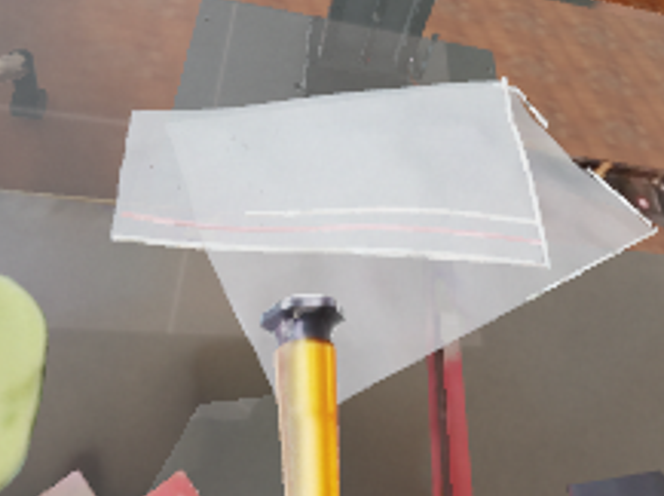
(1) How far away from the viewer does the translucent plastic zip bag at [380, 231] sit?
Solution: The camera is 5 inches from the translucent plastic zip bag at [380, 231].
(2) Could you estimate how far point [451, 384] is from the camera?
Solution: Maybe 5 inches.
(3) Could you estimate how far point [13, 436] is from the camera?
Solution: Approximately 4 inches.
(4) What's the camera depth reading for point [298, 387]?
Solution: I'd say 4 inches.
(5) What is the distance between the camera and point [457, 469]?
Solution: That's 4 inches.
